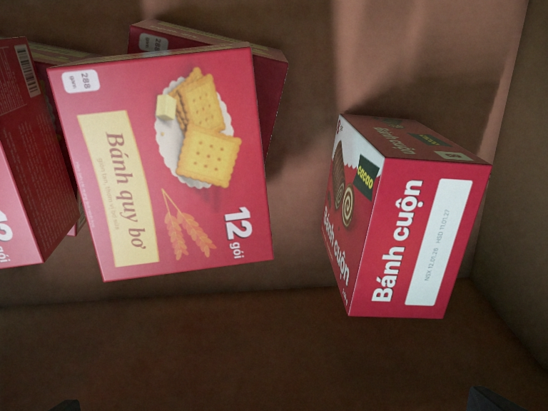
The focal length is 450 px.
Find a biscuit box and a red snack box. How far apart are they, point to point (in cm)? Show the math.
Biscuit box: pixel (200, 136), depth ≈ 21.6 cm
Red snack box: pixel (416, 215), depth ≈ 24.4 cm
Offset across the image ≈ 11.8 cm
Depth offset = 24.4 - 21.6 = 2.8 cm
Straight-line distance = sqrt(offset across the image^2 + depth offset^2) = sqrt(11.8^2 + 2.8^2) = 12.1 cm
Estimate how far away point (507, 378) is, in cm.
29.6
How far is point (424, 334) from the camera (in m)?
0.34
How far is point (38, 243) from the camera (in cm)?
23.5
